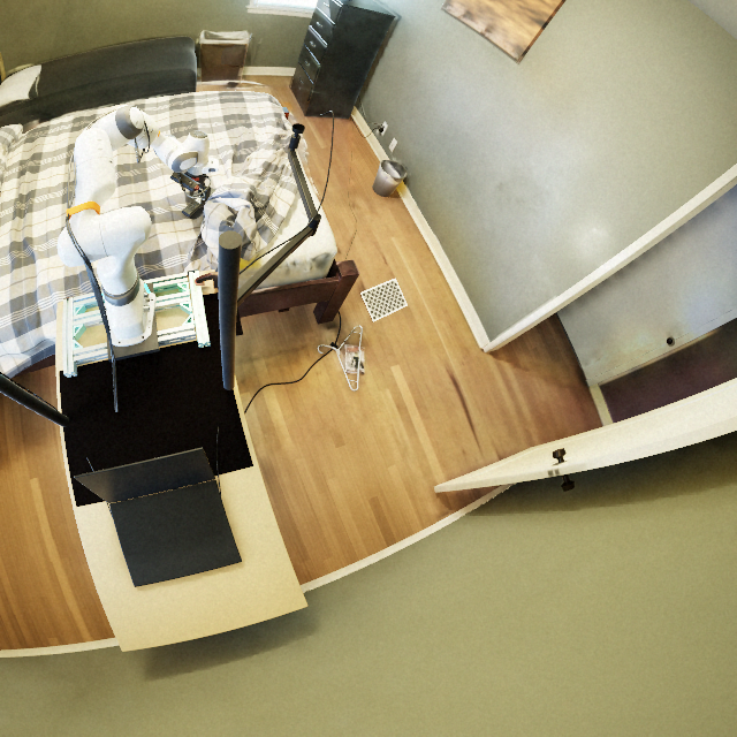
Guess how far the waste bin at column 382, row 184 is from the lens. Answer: roughly 8.3 ft
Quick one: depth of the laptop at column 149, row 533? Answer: roughly 2.6 ft
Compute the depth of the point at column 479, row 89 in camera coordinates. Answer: roughly 5.7 ft
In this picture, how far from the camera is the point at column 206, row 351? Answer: roughly 3.5 ft
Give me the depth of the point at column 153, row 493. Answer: roughly 2.8 ft
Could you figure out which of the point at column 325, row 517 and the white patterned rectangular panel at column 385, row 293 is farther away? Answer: the white patterned rectangular panel at column 385, row 293
